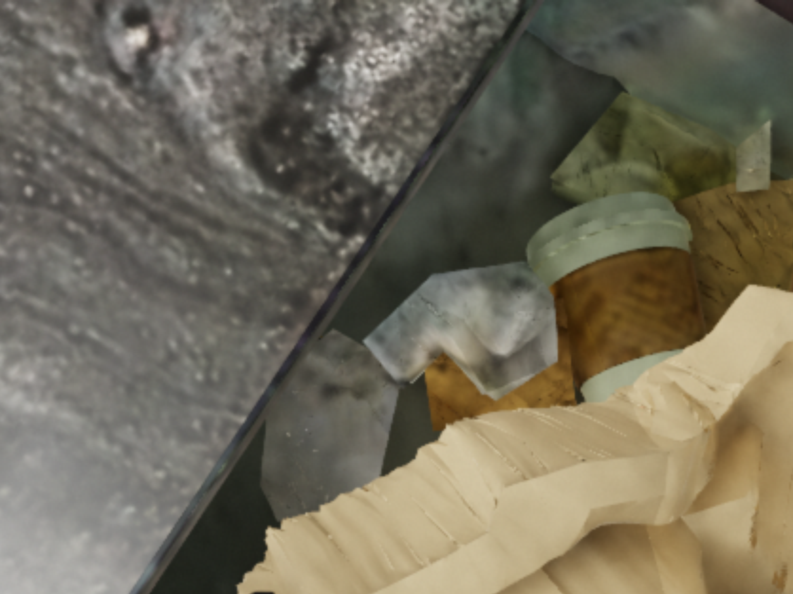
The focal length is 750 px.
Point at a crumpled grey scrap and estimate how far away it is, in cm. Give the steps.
Pixel: (454, 314)
Edge pixels: (370, 350), (555, 324)
Size in the image = sqrt((555 - 370)**2 + (350 - 324)**2) = 187 px
True size ~ 8.8 cm
Distance from the camera = focal length * true size / size in the image = 750 * 8.8 / 187 = 35.3 cm
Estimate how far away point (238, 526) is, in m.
0.435
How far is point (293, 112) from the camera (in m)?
0.166
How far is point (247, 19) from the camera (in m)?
0.168
